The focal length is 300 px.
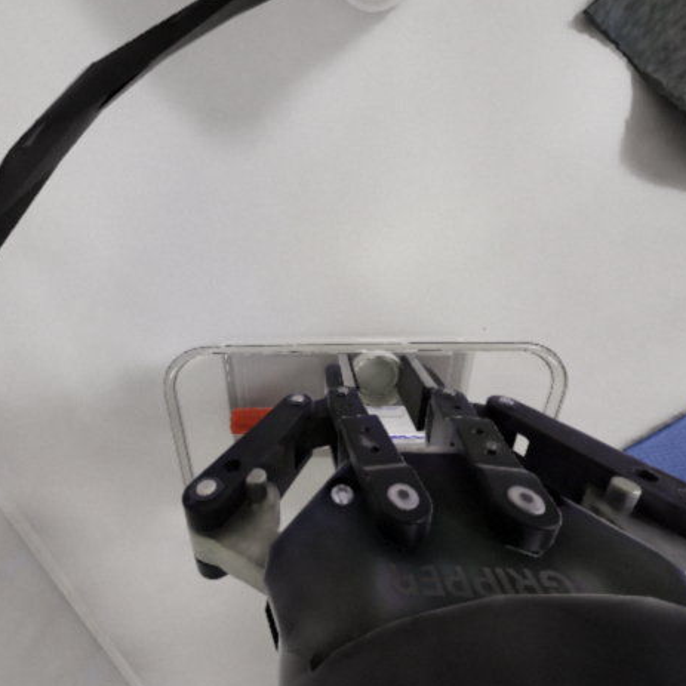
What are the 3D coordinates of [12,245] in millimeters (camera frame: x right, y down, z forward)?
(-178, -53, 136)

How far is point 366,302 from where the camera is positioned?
6.71 inches

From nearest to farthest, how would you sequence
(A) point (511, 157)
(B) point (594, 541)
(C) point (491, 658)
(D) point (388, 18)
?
(C) point (491, 658) → (B) point (594, 541) → (D) point (388, 18) → (A) point (511, 157)

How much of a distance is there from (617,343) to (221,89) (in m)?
0.243

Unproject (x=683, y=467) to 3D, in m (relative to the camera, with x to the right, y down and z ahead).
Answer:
(0.210, 0.079, 0.228)

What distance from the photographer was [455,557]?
65mm

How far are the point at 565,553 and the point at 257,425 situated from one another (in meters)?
0.081

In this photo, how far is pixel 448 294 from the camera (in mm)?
174

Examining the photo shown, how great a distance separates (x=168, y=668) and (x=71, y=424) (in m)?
0.305

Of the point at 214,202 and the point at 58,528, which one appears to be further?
the point at 58,528

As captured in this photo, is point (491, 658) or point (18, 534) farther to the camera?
point (18, 534)

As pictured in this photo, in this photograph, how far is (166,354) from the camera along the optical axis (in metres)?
0.167

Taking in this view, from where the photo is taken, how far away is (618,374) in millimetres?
204

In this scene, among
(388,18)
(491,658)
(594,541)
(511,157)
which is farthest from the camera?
(511,157)

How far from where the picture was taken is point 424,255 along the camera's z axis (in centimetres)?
16.5

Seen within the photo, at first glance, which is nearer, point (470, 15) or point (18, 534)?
point (470, 15)

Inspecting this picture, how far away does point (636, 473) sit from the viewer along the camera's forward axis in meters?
0.095

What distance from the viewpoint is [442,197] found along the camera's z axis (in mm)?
157

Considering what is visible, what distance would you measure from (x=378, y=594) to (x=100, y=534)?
0.277 m

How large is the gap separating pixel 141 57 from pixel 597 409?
0.261 metres

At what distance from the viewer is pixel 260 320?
167mm

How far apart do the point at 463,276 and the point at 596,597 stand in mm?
151

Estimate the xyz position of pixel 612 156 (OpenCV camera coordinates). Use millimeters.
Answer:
(118, -85, 160)
